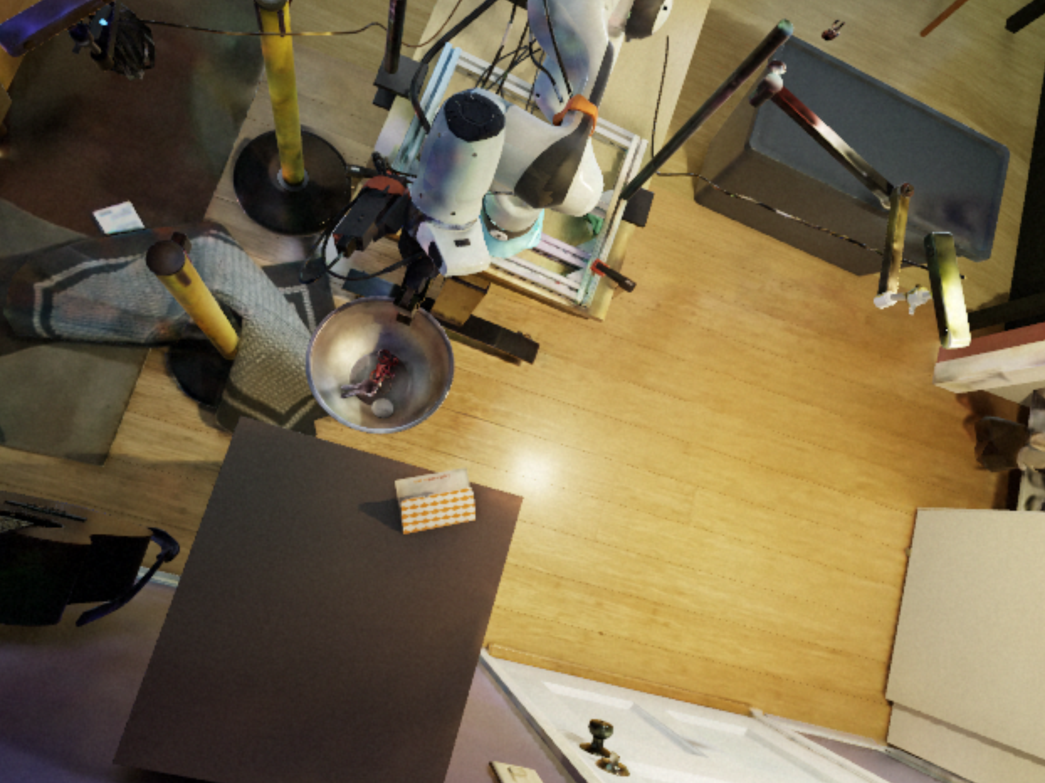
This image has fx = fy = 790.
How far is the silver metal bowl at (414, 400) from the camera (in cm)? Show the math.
Actual size ≈ 19.6 cm
Opposite edges: (306, 364), (454, 364)
Apparent size = 454 - 306 = 148 px
Depth = focal length × actual size / apparent size = 790 × 19.6 / 148 = 104.6 cm
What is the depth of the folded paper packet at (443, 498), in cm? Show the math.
Actual size ≈ 9.4 cm
Opposite edges: (398, 507), (473, 493)
Apparent size = √((473 - 398)² + (507 - 493)²) = 76 px
Depth = focal length × actual size / apparent size = 790 × 9.4 / 76 = 97.7 cm
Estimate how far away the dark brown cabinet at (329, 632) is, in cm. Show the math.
Actual size ≈ 36.5 cm
Opposite edges: (176, 589), (473, 674)
Apparent size = √((473 - 176)² + (674 - 589)²) = 309 px
Depth = focal length × actual size / apparent size = 790 × 36.5 / 309 = 93.3 cm
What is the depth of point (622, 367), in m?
2.71
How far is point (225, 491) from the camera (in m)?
0.94
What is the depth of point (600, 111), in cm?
186.7
